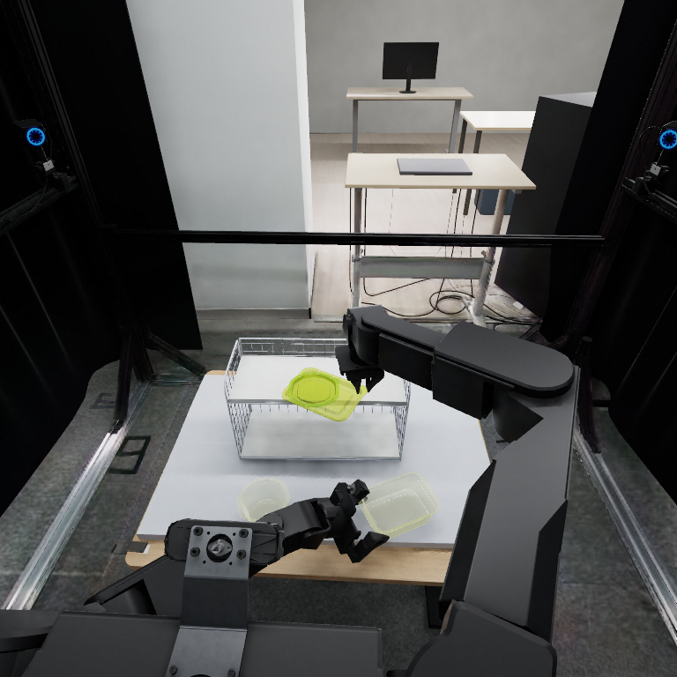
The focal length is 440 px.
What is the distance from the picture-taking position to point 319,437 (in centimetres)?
110.9

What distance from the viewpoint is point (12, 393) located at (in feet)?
4.831

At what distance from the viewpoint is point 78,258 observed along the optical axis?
1.807 m

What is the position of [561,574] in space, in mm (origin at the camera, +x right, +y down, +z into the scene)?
(742, 786, 1478)

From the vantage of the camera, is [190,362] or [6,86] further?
[190,362]

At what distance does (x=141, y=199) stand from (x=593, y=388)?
2238 mm

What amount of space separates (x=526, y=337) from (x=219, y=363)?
1.731m

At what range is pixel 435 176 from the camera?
2077 mm

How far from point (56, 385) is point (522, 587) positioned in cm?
178.5

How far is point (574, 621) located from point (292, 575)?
3.380ft

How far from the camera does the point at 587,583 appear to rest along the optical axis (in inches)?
57.30

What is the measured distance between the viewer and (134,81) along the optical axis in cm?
150.1

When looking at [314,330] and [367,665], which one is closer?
[367,665]

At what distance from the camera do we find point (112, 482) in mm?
1776

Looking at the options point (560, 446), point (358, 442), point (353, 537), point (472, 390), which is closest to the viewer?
point (560, 446)

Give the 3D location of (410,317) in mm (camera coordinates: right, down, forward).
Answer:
(440, -127, 2719)

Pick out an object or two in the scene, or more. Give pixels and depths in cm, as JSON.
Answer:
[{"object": "rectangular clear container", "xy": [412, 507], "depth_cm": 95.9}]

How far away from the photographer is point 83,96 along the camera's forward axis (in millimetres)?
1557
